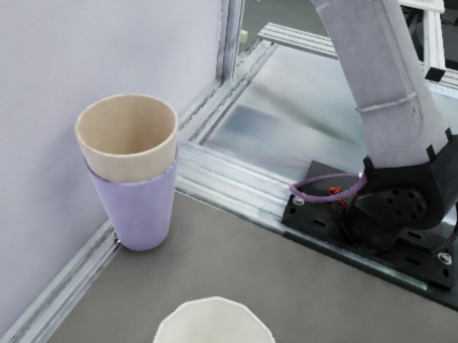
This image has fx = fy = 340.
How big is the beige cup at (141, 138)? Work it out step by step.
True size ≈ 8.2 cm
Endpoints: (76, 138), (177, 138)
Apparent size = 177 - 76 = 101 px
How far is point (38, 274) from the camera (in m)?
0.38
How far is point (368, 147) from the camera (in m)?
0.33
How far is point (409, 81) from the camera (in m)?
0.29
